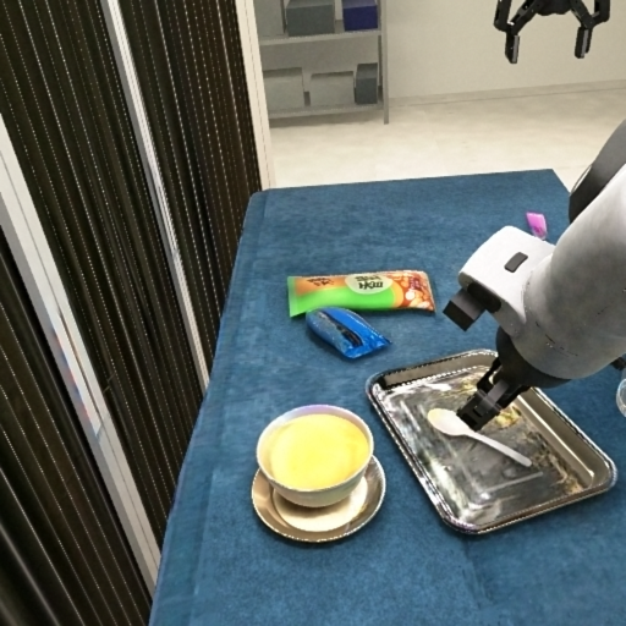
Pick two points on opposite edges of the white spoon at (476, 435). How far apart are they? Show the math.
True size: about 12.9 cm
Edges: (429, 412), (531, 463)
Size in pixels = sqrt((531 - 429)^2 + (463 - 412)^2) = 114 px
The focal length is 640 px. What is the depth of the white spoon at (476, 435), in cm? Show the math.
Depth = focal length * true size / size in pixels = 640 * 12.9 / 114 = 72.4 cm
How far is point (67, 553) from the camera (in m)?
0.82
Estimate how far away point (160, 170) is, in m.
1.32
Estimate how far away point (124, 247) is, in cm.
112.7
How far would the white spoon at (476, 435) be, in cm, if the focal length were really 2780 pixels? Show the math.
Depth = focal length * true size / size in pixels = 2780 * 12.9 / 114 = 314.6 cm
